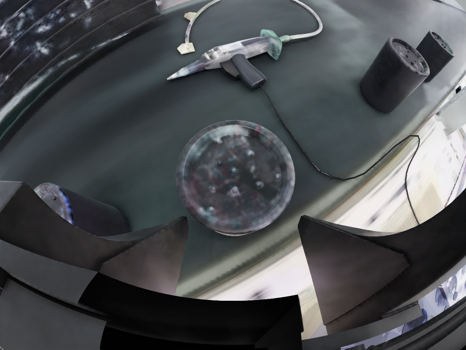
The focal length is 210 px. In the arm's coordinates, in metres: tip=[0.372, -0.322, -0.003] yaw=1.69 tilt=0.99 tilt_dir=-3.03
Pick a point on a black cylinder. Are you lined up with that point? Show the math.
Black cylinder: pixel (229, 156)
Going straight down, the gripper lands at: (240, 227)
Offset right in the image ≈ -0.009 m
Offset up in the image ≈ 0.039 m
Image right, in the arm's axes = (cos(yaw), sin(yaw)) = (cos(1.69), sin(1.69)) = (-0.119, 0.993)
Image up, in the arm's axes = (-sin(yaw), cos(yaw)) = (-0.993, -0.119)
Move = offset right × image right + offset up × image up = -0.009 × (-0.119, 0.993) + 0.039 × (-0.993, -0.119) = (-0.038, -0.014) m
New position = tip + move = (0.372, -0.322) + (-0.038, -0.014) = (0.334, -0.336) m
Length of the move = √((-0.038)² + (-0.014)²) = 0.040 m
Lined up (within 0.02 m)? 0.040 ≥ 0.02, so no
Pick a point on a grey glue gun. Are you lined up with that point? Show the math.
Grey glue gun: pixel (218, 56)
Going straight down, the gripper lands at: (240, 227)
Offset right in the image ≈ -0.026 m
Offset up in the image ≈ 0.215 m
Image right, in the arm's axes = (cos(yaw), sin(yaw)) = (cos(1.69), sin(1.69)) = (-0.119, 0.993)
Image up, in the arm's axes = (-sin(yaw), cos(yaw)) = (-0.993, -0.119)
Move = offset right × image right + offset up × image up = -0.026 × (-0.119, 0.993) + 0.215 × (-0.993, -0.119) = (-0.210, -0.051) m
New position = tip + move = (0.372, -0.322) + (-0.210, -0.051) = (0.162, -0.373) m
Length of the move = √((-0.210)² + (-0.051)²) = 0.216 m
Lined up (within 0.02 m)? 0.216 ≥ 0.02, so no
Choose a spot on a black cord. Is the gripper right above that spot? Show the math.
Black cord: pixel (338, 179)
Going straight down, the gripper lands at: (240, 227)
Offset right in the image ≈ 0.115 m
Offset up in the image ≈ 0.050 m
Image right, in the arm's axes = (cos(yaw), sin(yaw)) = (cos(1.69), sin(1.69)) = (-0.119, 0.993)
Image up, in the arm's axes = (-sin(yaw), cos(yaw)) = (-0.993, -0.119)
Move = offset right × image right + offset up × image up = 0.115 × (-0.119, 0.993) + 0.050 × (-0.993, -0.119) = (-0.063, 0.108) m
New position = tip + move = (0.372, -0.322) + (-0.063, 0.108) = (0.309, -0.214) m
Length of the move = √((-0.063)² + 0.108²) = 0.125 m
Lined up (within 0.02 m)? 0.125 ≥ 0.02, so no
